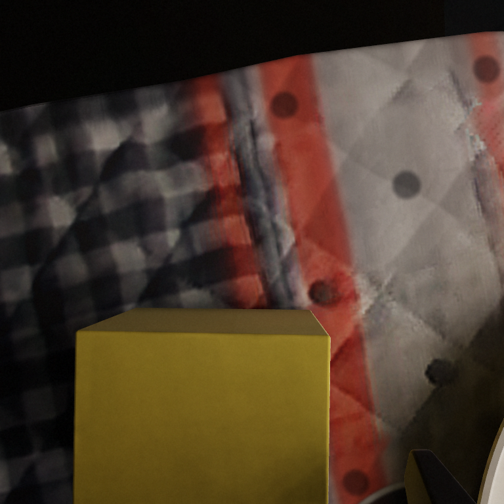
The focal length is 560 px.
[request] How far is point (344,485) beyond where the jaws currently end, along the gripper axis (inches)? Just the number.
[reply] 1.6
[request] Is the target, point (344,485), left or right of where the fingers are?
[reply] right
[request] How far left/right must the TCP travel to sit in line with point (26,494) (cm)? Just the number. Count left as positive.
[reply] 6.4
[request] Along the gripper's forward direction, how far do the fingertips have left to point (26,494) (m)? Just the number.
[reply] 0.039
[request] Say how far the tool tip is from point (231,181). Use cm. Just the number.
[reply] 9.5
